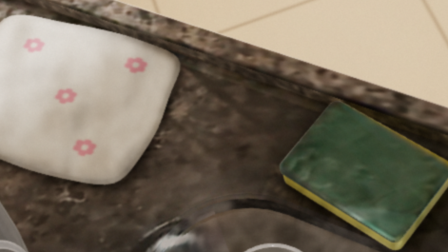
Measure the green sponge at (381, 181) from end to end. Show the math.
Actual span ≈ 11.3 cm
Edge pixels: (305, 133), (428, 211)
Span in pixels = √((428 − 305)² + (211 − 133)²) = 146 px
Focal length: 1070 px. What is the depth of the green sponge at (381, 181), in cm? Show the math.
Depth = focal length × actual span / span in pixels = 1070 × 11.3 / 146 = 82.8 cm
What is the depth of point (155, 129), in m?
0.908
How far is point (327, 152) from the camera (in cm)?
83.7
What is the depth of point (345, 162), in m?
0.828
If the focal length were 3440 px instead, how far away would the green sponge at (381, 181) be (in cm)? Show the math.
Depth = focal length × actual span / span in pixels = 3440 × 11.3 / 146 = 266.2 cm
